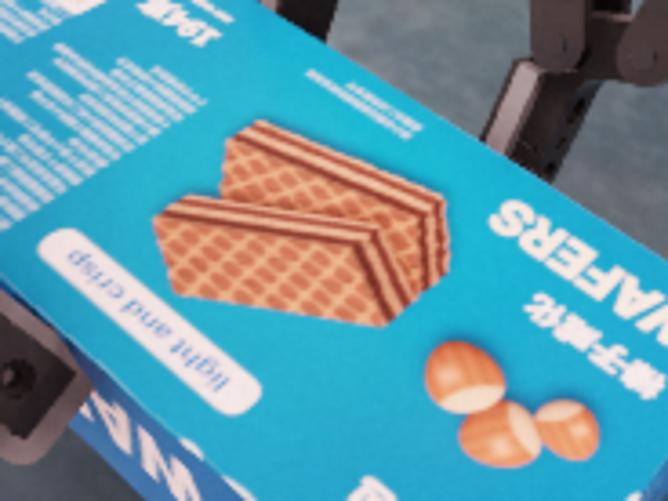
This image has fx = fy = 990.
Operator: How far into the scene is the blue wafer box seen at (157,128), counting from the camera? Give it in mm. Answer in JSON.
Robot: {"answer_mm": 211}
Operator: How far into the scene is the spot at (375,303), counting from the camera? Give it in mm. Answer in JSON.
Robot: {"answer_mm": 183}
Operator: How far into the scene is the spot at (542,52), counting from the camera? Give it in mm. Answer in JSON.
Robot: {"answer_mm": 203}
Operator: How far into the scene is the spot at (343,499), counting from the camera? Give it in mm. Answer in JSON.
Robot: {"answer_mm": 156}
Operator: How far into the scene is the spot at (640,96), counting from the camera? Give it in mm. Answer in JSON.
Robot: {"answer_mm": 403}
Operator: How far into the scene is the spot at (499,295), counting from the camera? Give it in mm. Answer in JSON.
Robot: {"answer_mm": 185}
